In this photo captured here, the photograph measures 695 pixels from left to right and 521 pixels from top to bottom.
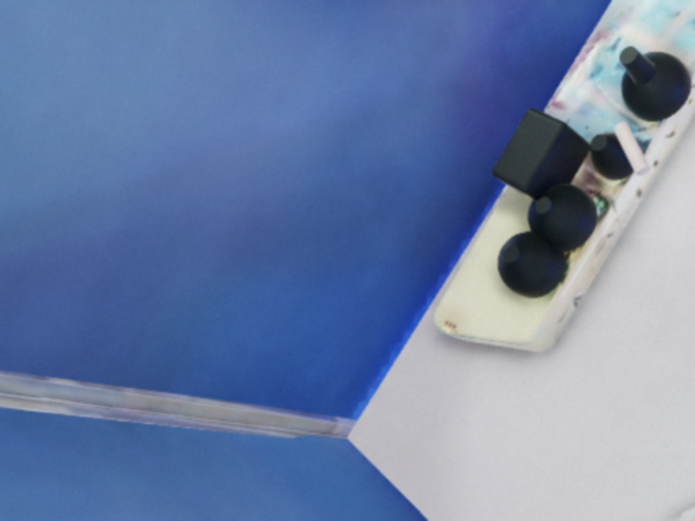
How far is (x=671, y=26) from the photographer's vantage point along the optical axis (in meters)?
0.55

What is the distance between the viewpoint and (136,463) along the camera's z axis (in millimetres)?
476

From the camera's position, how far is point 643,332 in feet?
1.80

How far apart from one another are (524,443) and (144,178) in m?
0.29

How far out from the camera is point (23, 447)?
0.43m

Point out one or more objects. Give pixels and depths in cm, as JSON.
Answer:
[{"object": "black power adapter", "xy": [535, 155], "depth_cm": 53.6}]

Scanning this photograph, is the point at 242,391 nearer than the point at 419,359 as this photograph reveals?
Yes

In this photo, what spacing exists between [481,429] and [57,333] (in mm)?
282

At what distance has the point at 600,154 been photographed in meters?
0.53

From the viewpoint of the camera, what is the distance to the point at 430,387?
63.4 cm

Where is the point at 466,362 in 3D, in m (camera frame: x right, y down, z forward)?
(0.082, 0.070, 0.621)

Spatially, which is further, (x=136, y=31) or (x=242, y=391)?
(x=242, y=391)

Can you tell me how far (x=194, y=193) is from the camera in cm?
48.3

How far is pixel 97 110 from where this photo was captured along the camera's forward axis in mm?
421

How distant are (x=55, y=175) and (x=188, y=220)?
0.279ft

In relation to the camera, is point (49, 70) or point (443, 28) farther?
point (443, 28)

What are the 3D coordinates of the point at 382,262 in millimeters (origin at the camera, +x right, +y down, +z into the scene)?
(24, 1, 620)

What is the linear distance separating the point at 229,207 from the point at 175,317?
7.2 centimetres
